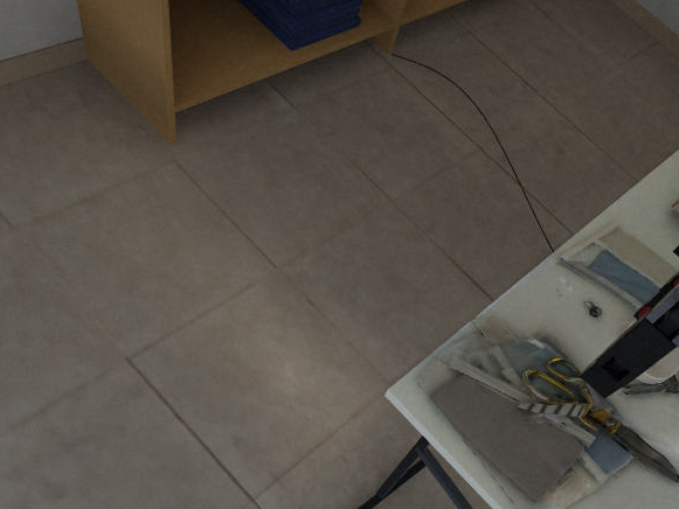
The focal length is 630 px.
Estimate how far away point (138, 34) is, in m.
1.58
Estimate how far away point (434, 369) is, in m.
0.82
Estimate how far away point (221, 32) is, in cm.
190.7
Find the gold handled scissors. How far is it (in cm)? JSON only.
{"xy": [626, 444], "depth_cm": 83.9}
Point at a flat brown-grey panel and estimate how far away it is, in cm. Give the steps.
Pixel: (478, 416)
Edge pixels: (449, 364), (566, 471)
Apparent size = sqrt((566 - 449)**2 + (471 - 364)**2) = 159 px
True size ~ 20.1 cm
Depth = focal length * true size / apparent size = 630 * 20.1 / 159 = 79.6 cm
